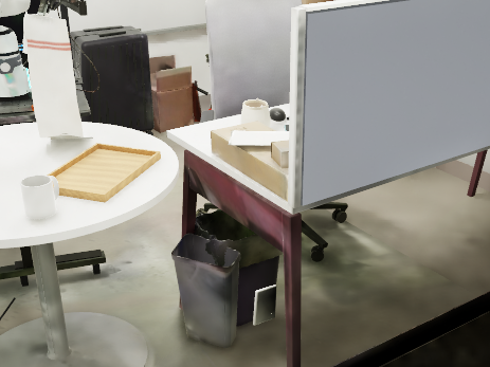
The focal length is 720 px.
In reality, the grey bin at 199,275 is twenty-one centimetres wide.
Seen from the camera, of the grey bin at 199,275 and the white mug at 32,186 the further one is the grey bin.
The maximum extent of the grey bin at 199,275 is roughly thirty-nine centimetres.
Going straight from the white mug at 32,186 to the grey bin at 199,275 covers seventy-two centimetres.
